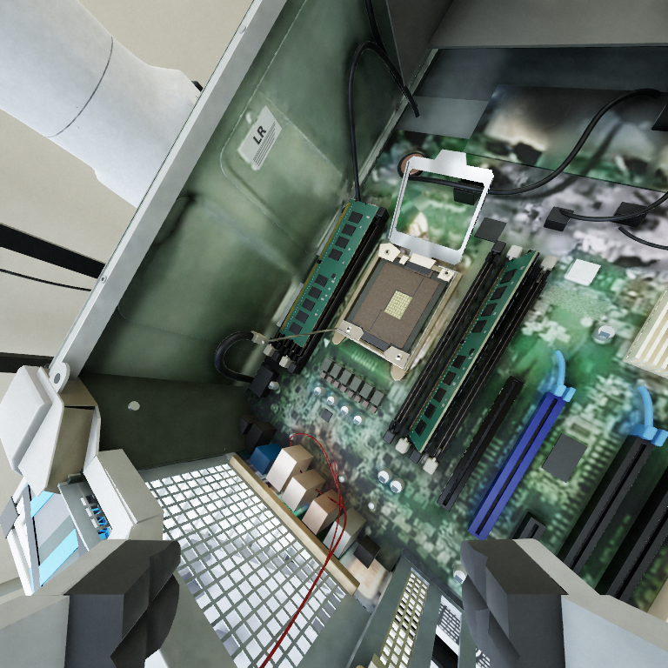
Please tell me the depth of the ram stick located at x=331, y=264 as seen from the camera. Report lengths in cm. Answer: 25.3
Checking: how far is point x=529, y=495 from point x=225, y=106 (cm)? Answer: 27.6
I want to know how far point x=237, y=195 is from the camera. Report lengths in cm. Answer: 18.9
